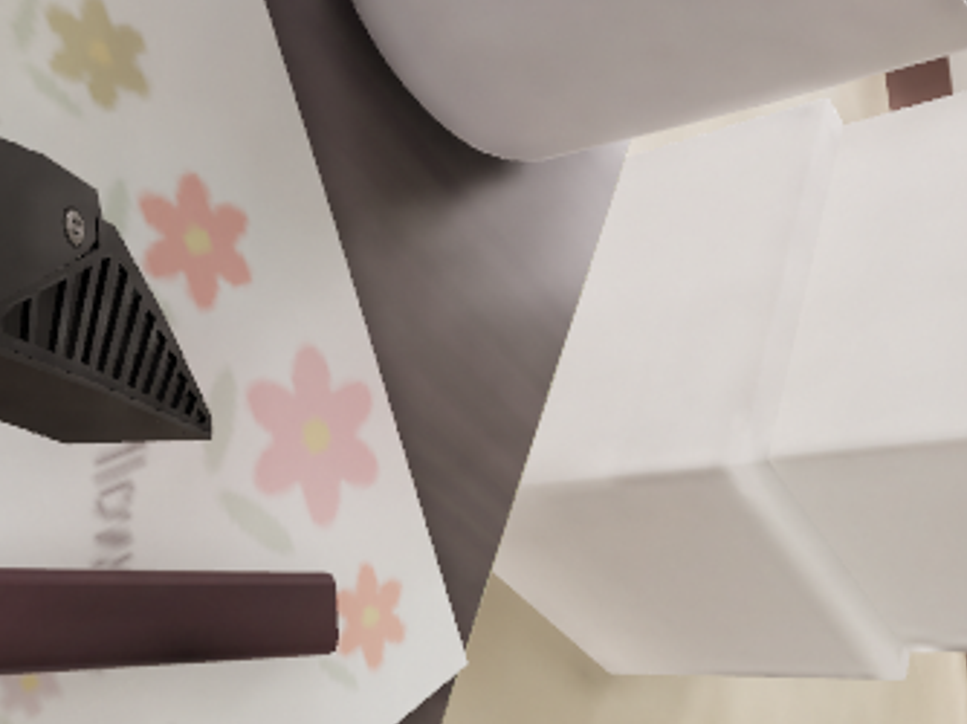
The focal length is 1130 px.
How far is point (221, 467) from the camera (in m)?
0.273
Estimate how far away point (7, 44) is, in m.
0.237
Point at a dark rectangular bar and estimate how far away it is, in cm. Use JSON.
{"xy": [288, 612], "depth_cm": 26.6}
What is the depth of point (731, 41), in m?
0.289
